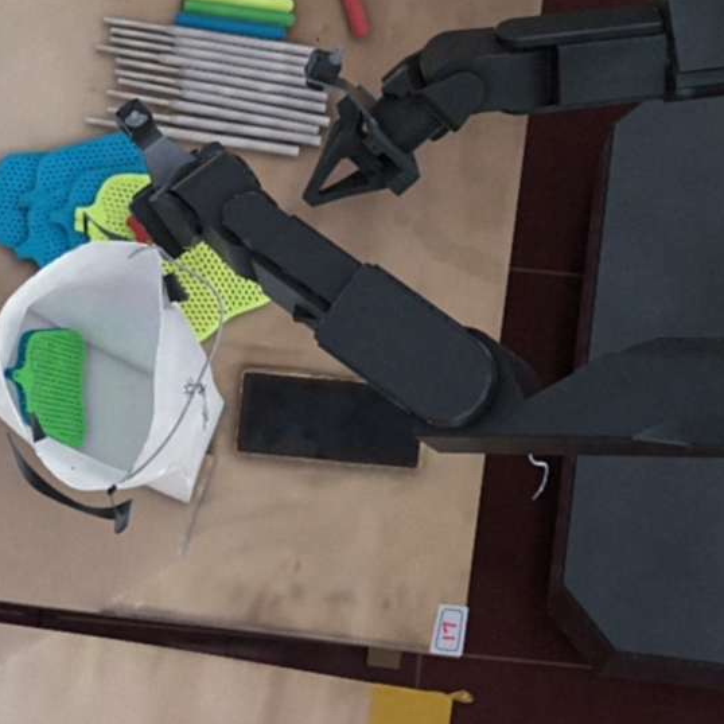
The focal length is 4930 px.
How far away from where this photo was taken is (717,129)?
5092mm

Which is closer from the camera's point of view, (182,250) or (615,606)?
(182,250)

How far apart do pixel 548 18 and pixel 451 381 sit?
448 mm

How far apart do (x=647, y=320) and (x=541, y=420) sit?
0.953 meters

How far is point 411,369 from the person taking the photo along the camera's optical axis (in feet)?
13.612

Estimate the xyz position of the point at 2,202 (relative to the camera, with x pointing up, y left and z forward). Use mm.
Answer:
(147, 331, 4529)

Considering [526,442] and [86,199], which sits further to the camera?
[86,199]

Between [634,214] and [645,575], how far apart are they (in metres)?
0.374

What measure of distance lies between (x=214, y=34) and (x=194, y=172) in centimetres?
27.2

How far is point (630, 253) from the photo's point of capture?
506.5 cm

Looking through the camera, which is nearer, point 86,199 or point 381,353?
point 381,353

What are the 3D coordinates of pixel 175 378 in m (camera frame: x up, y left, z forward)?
(-0.015, 0.161, 4.269)

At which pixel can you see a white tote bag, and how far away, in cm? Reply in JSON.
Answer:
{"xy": [179, 408], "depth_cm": 427.5}

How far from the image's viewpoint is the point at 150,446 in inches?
166.89

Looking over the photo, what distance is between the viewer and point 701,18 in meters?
4.418

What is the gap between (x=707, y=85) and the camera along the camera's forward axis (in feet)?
14.514

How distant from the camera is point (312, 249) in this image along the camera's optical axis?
4.243 metres

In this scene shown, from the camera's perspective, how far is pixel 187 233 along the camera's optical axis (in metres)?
4.333
